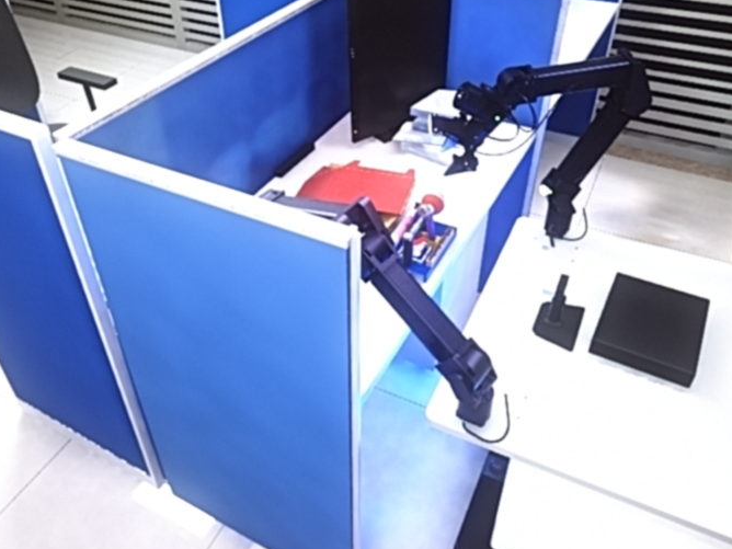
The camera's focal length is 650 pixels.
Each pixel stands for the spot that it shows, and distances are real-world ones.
**Question:** Quick check: how far is the spot at pixel (190,70) from the spot at pixel (401,194)?
**Answer:** Estimated: 0.60 meters.

**Question:** Along the viewing direction, how far away is the upright monitor seen at (418,24)?
**Answer:** Looks like 1.83 meters.

**Question:** The spot at pixel (572,64) or the spot at pixel (192,242), which one's closer?
**Answer:** the spot at pixel (192,242)

